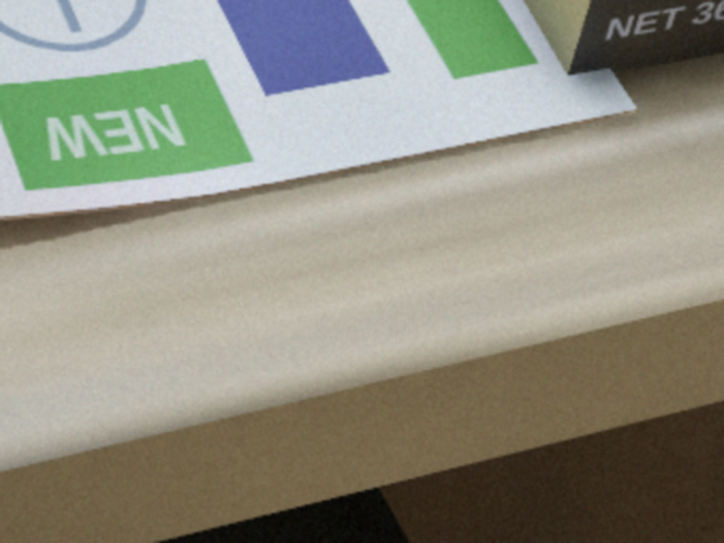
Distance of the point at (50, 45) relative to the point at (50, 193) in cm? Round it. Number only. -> 5
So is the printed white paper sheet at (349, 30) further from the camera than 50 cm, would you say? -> Yes.
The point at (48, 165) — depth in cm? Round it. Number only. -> 87
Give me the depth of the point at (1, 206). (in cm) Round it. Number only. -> 85
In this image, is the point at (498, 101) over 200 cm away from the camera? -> No.
